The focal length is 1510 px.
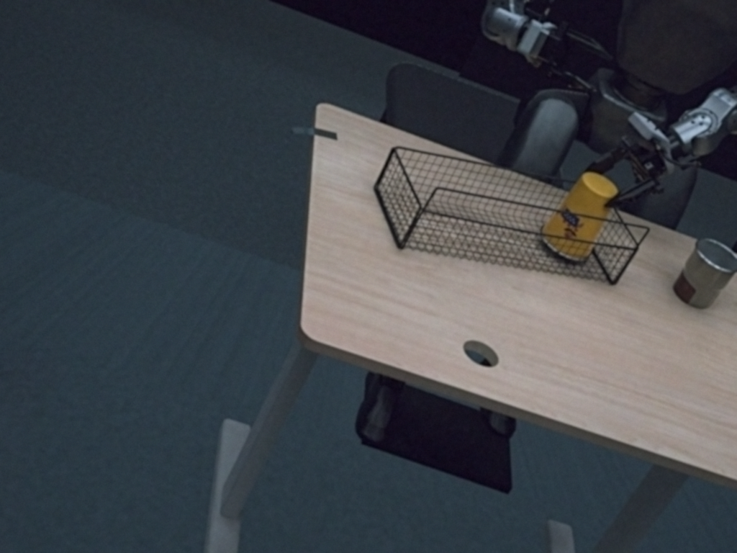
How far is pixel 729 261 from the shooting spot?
2.316 metres

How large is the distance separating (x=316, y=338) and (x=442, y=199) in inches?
18.64

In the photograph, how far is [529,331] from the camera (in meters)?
2.072

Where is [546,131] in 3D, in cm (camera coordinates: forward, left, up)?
(246.7, -29.2, 23.8)

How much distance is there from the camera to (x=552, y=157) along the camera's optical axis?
8.115 feet

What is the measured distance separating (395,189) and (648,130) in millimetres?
375

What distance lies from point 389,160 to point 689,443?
0.580 meters

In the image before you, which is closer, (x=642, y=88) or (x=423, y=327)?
(x=423, y=327)

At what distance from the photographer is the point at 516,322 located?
2078mm

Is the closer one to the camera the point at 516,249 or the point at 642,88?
the point at 516,249

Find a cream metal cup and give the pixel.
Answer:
[720, 262]

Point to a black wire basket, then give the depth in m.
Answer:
[412, 227], 2.077 m

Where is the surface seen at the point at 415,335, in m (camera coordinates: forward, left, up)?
(1.957, -0.061, -0.076)

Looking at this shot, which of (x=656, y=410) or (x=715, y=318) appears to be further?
(x=715, y=318)

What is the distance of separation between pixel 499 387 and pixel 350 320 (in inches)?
8.32

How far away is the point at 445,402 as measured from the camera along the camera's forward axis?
9.507ft

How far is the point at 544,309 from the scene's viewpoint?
2.131m

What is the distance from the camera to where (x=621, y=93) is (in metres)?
2.485

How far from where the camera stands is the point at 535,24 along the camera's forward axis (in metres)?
2.123
